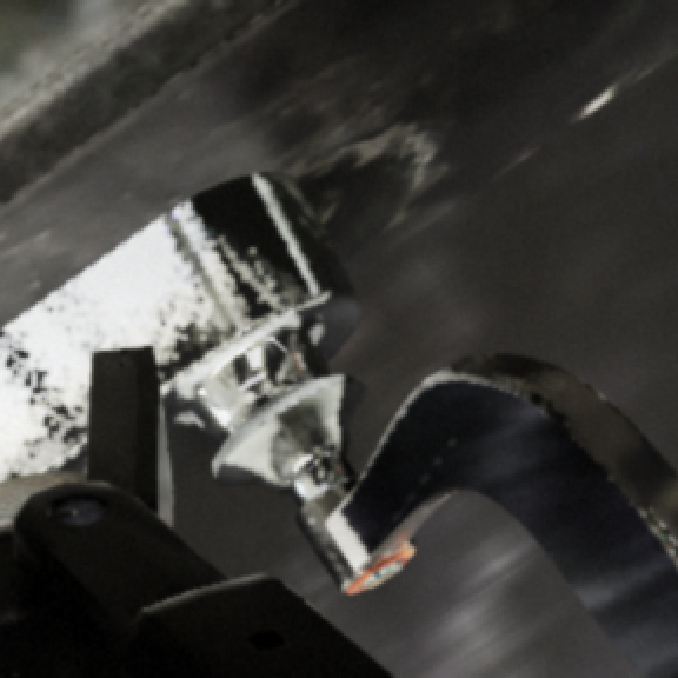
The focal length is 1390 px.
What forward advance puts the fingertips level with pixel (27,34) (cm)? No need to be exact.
Around 6cm.

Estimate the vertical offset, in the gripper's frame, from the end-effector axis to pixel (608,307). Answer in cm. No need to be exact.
3cm down.

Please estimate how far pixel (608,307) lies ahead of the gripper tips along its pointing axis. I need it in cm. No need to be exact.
Around 11cm.

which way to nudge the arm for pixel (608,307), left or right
Right.

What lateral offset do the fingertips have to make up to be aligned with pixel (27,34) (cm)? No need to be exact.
5cm to the left.

